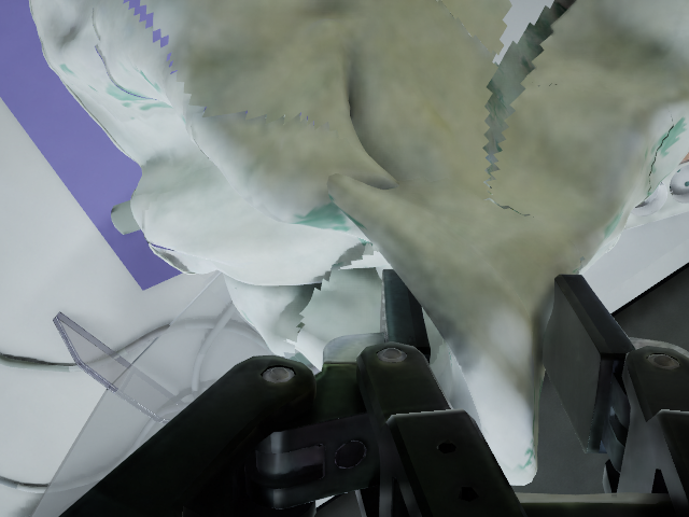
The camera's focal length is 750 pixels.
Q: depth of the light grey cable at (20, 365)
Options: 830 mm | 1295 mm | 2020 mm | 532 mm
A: 830 mm
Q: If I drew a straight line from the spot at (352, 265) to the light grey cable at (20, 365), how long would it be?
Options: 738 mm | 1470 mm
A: 738 mm
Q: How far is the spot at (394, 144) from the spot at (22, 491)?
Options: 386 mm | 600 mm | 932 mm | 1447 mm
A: 932 mm
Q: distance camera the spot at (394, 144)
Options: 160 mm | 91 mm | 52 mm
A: 160 mm
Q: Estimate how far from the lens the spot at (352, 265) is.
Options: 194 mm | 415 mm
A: 194 mm
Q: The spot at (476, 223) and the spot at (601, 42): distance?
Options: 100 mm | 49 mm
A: 100 mm
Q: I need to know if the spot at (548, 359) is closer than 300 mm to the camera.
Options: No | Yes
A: Yes
